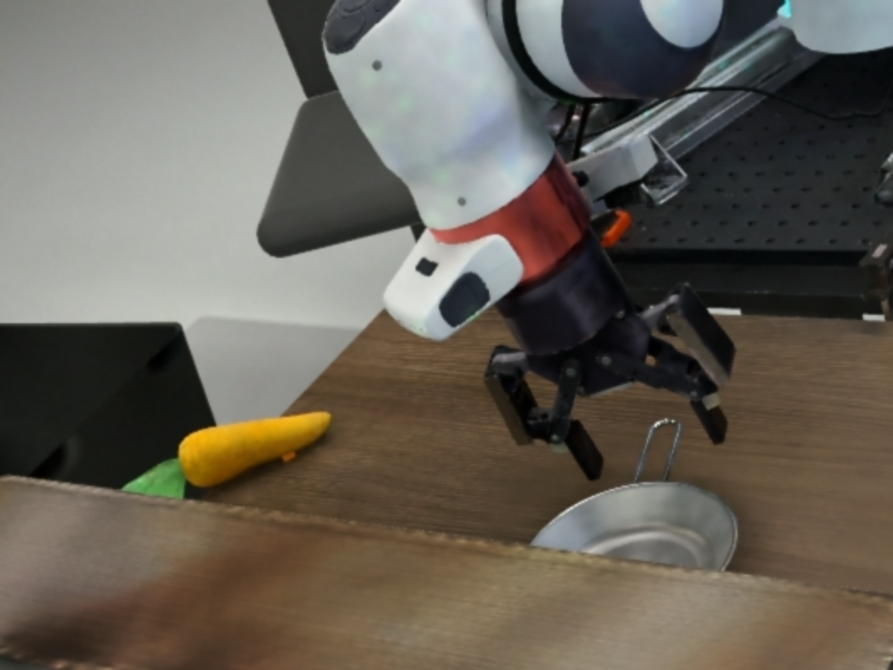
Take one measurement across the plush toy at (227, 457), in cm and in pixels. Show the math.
True size ≈ 4.0 cm
Opposite edges: (216, 427), (235, 477)
Size in the image = sqrt((235 - 216)^2 + (477 - 427)^2) = 53 px
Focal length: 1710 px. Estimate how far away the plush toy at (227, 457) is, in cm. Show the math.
Depth = focal length * true size / size in the image = 1710 * 4.0 / 53 = 129.1 cm
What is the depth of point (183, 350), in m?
2.303
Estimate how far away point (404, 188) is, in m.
2.171
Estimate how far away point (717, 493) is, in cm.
108.6
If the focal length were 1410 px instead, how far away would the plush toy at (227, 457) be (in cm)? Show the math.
Depth = focal length * true size / size in the image = 1410 * 4.0 / 53 = 106.4 cm
